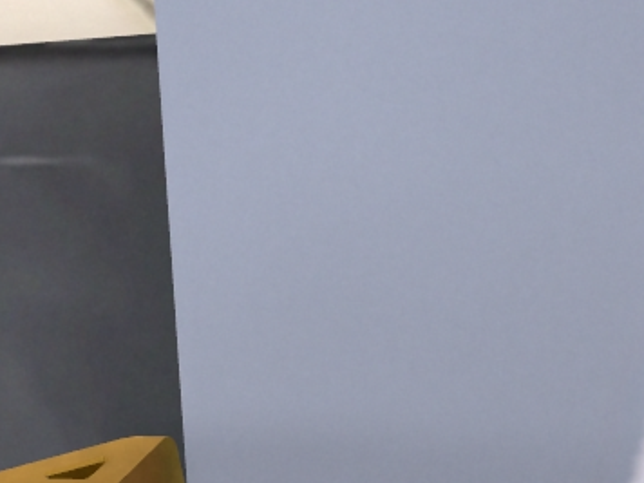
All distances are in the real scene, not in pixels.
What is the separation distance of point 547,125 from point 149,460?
57 mm

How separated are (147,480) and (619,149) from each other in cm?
6.2

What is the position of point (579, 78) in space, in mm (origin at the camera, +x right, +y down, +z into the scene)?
(25, -16, 73)

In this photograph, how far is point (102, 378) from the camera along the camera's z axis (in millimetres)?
143

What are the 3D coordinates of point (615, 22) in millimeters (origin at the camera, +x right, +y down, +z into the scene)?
(28, -21, 71)

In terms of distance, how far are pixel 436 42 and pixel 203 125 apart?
25 mm

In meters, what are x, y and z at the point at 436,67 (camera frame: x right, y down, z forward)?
(0.011, -0.017, 0.075)

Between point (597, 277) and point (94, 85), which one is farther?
point (94, 85)

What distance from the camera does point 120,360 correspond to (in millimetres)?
142

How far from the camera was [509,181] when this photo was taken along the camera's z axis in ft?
0.25

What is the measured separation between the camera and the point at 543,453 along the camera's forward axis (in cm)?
8.5

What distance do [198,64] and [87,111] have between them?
0.184ft

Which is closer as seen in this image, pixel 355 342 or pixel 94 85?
pixel 355 342

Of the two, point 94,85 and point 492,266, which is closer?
point 492,266

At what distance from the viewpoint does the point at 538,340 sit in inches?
3.21

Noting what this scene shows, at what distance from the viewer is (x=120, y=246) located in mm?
135

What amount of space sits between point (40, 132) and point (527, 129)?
8.6cm

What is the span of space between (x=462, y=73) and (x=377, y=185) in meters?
0.01

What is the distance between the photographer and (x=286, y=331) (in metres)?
0.09

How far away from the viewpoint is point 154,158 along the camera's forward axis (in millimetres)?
130

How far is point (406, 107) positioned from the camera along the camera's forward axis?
0.08m
